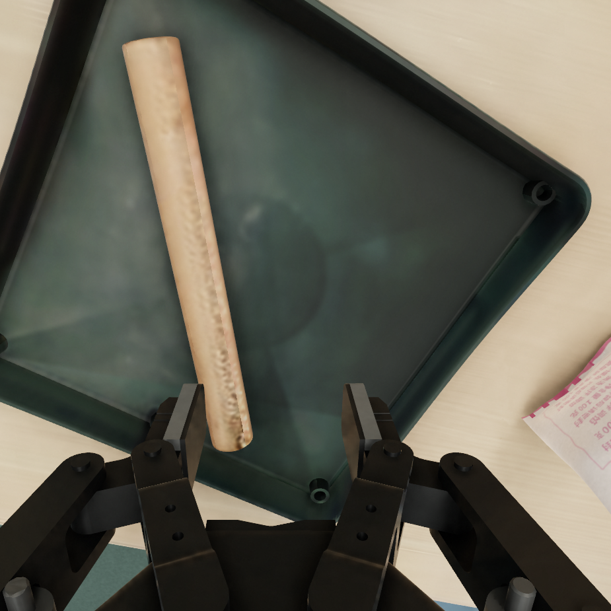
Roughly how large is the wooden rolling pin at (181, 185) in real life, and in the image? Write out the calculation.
True span ≈ 23.7 cm
Opposite edges: (149, 37), (240, 449)
Span in the image = sqrt((240 - 149)^2 + (449 - 37)^2) = 422 px
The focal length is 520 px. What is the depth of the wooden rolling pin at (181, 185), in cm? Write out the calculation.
Depth = focal length * true span / span in the image = 520 * 23.7 / 422 = 29.2 cm
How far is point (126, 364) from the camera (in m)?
0.35
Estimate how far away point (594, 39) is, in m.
0.27
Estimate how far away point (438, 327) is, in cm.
33.5
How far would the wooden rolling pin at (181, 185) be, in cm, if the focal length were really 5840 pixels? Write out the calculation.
Depth = focal length * true span / span in the image = 5840 * 23.7 / 422 = 328.0 cm
